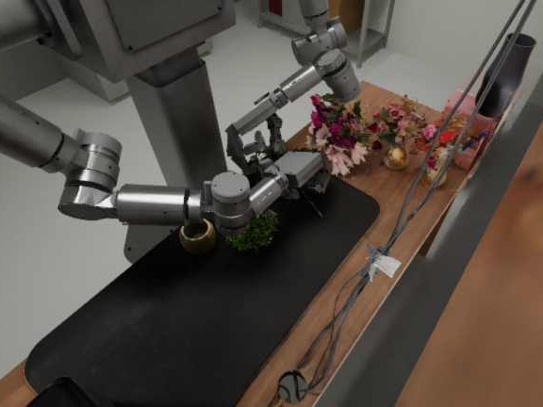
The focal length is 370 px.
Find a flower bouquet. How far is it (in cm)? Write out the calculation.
Position in the image: (395, 116)
Edges: (378, 137), (414, 115)
Apparent size = √((414 - 378)² + (137 - 115)²) = 42 px
Real size ≈ 10.8 cm
Depth = focal length × real size / apparent size = 370 × 10.8 / 42 = 95.1 cm
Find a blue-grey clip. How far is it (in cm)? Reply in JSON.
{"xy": [373, 271], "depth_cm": 71.2}
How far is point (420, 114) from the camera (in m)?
1.252
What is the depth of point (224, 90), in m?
2.554
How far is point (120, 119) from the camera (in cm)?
231.1
